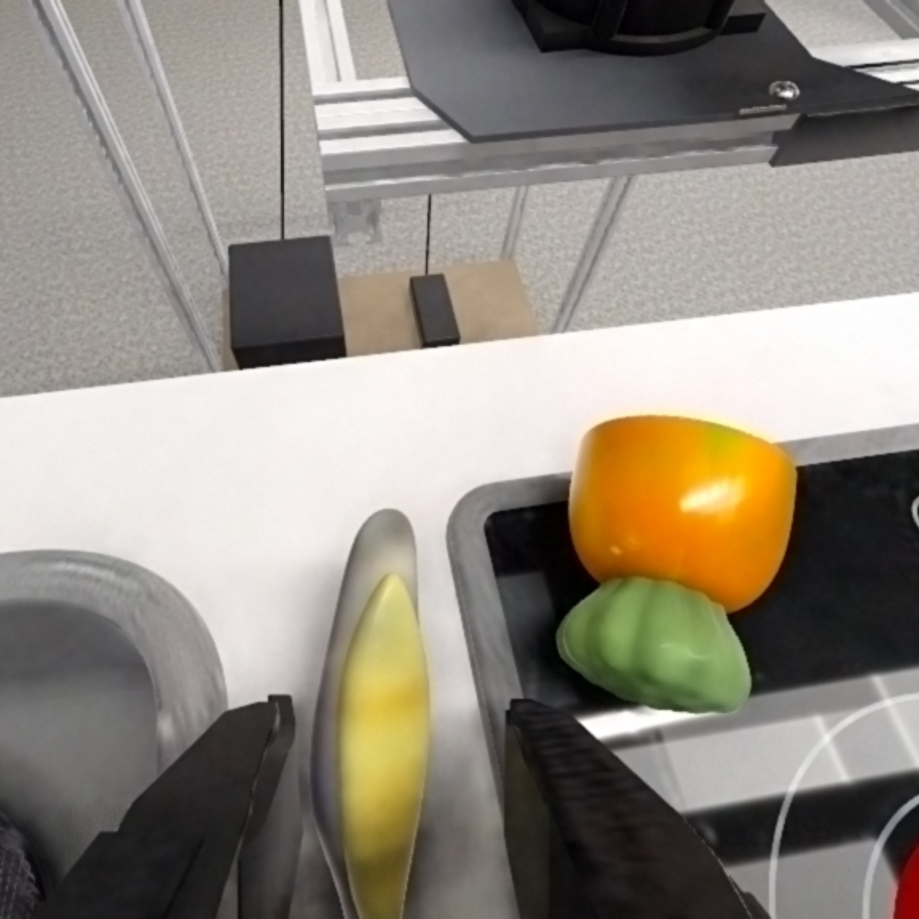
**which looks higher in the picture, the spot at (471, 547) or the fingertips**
the spot at (471, 547)

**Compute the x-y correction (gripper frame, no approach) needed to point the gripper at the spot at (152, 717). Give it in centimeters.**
left by 7.4, then down by 2.6

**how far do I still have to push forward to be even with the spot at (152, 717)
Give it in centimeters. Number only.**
6.8

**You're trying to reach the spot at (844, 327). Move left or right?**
right

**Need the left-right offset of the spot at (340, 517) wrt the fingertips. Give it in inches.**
left by 0.6

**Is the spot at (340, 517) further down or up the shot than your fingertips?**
up

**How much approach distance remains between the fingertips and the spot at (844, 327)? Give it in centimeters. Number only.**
6.3

